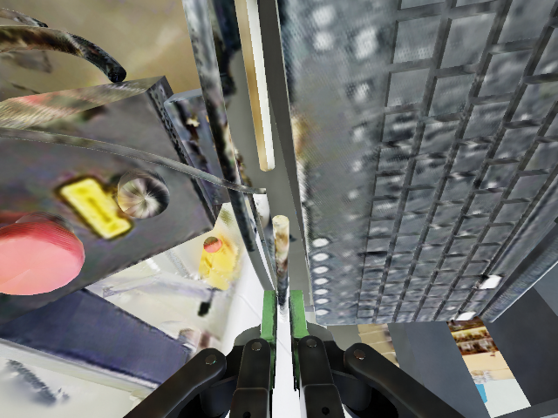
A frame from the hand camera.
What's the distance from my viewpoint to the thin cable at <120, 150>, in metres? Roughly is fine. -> 0.11
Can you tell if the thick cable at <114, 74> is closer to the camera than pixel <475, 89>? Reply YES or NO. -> NO
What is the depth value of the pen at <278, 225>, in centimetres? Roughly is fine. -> 10
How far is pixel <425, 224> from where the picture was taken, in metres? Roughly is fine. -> 0.15
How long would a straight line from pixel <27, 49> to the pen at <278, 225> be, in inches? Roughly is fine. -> 7
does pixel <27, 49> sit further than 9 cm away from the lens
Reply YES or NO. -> YES
